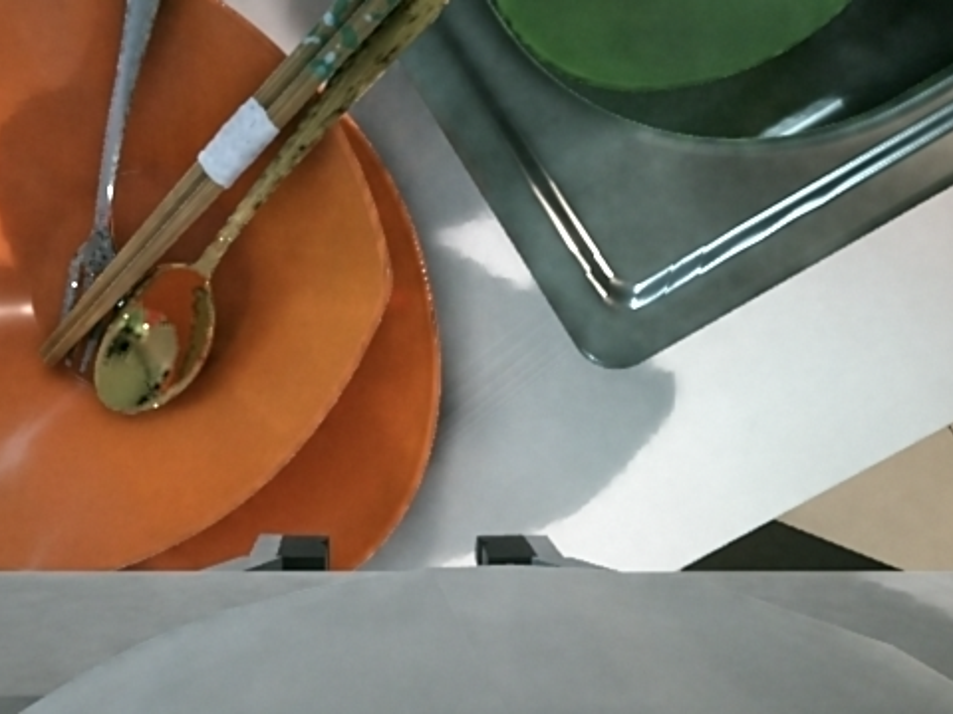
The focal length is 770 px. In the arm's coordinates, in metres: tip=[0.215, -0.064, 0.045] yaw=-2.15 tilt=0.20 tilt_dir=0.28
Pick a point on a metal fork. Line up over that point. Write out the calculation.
Metal fork: at (82, 258)
Where the gripper would land: (439, 496)
Error right in the picture: about -0.132 m
Error up in the picture: about 0.090 m
Picture right, in the arm's axes = (cos(yaw), sin(yaw)) = (cos(-2.15), sin(-2.15)) = (-0.547, -0.837)
Picture up, in the arm's axes = (-sin(yaw), cos(yaw)) = (0.837, -0.547)
Move = error right * picture right + error up * picture up = -0.132 * (-0.547, -0.837) + 0.090 * (0.837, -0.547) = (0.148, 0.061) m
Goal = tip + move = (0.215, -0.064) + (0.148, 0.061) = (0.363, -0.003) m
Distance to move = sqrt(0.148^2 + 0.061^2) = 0.160 m
Lined up before moving (within 0.02 m)? 0.160 >= 0.02, so no
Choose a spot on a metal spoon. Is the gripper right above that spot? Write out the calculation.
Metal spoon: at (161, 356)
Where the gripper would land: (439, 496)
Error right in the picture: about -0.104 m
Error up in the picture: about 0.054 m
Picture right, in the arm's axes = (cos(yaw), sin(yaw)) = (cos(-2.15), sin(-2.15)) = (-0.547, -0.837)
Picture up, in the arm's axes = (-sin(yaw), cos(yaw)) = (0.837, -0.547)
Move = error right * picture right + error up * picture up = -0.104 * (-0.547, -0.837) + 0.054 * (0.837, -0.547) = (0.102, 0.058) m
Goal = tip + move = (0.215, -0.064) + (0.102, 0.058) = (0.317, -0.006) m
Distance to move = sqrt(0.102^2 + 0.058^2) = 0.117 m
Lined up (within 0.02 m)? 0.117 >= 0.02, so no
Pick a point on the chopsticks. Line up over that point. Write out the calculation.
Chopsticks: at (350, 16)
Where the gripper would land: (439, 496)
Error right in the picture: about -0.021 m
Error up in the picture: about 0.150 m
Picture right, in the arm's axes = (cos(yaw), sin(yaw)) = (cos(-2.15), sin(-2.15)) = (-0.547, -0.837)
Picture up, in the arm's axes = (-sin(yaw), cos(yaw)) = (0.837, -0.547)
Move = error right * picture right + error up * picture up = -0.021 * (-0.547, -0.837) + 0.150 * (0.837, -0.547) = (0.137, -0.064) m
Goal = tip + move = (0.215, -0.064) + (0.137, -0.064) = (0.352, -0.128) m
Distance to move = sqrt(0.137^2 + (-0.064)^2) = 0.151 m
Lined up before moving (within 0.02 m)? 0.151 >= 0.02, so no
